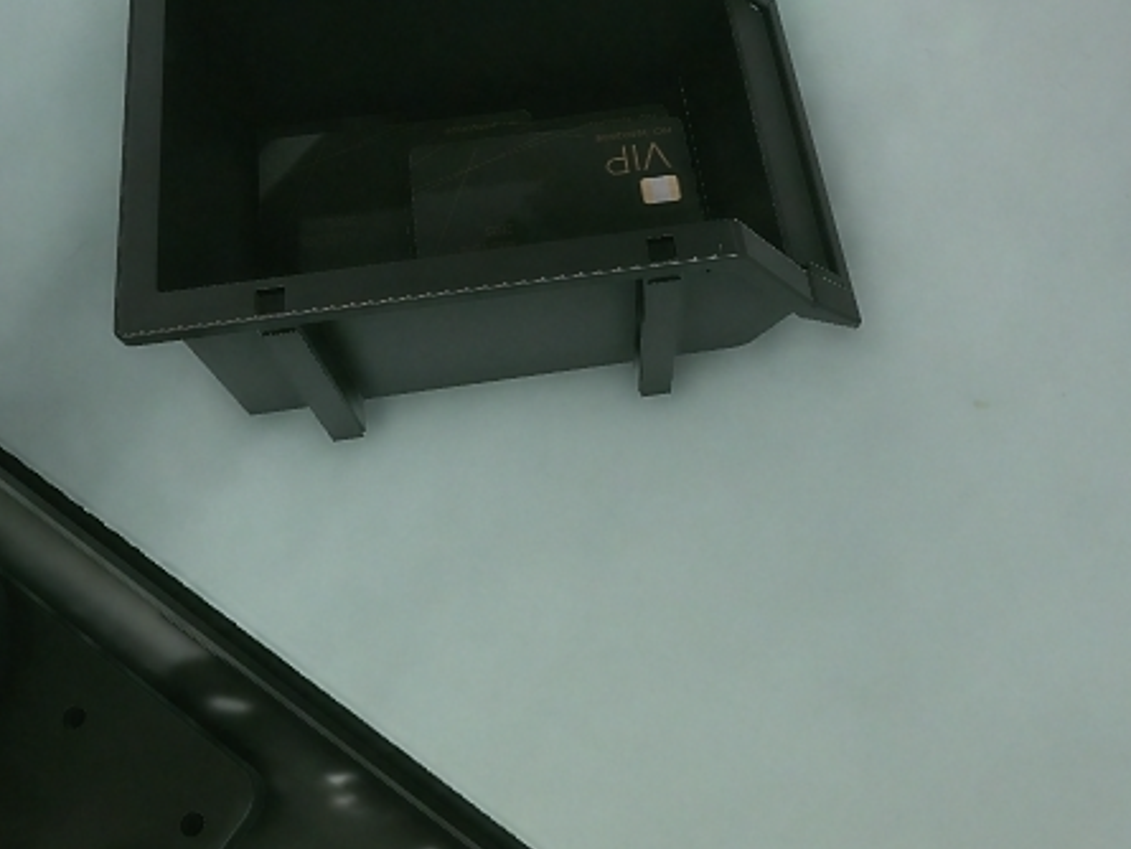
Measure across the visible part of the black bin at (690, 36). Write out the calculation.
Actual size ≈ 18.5 cm
Edge pixels: (119, 198), (808, 124)
Size in the image = √((808 - 119)² + (198 - 124)²) = 693 px
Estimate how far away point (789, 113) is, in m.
0.34
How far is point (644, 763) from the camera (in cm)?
28.8
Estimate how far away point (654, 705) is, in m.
0.29
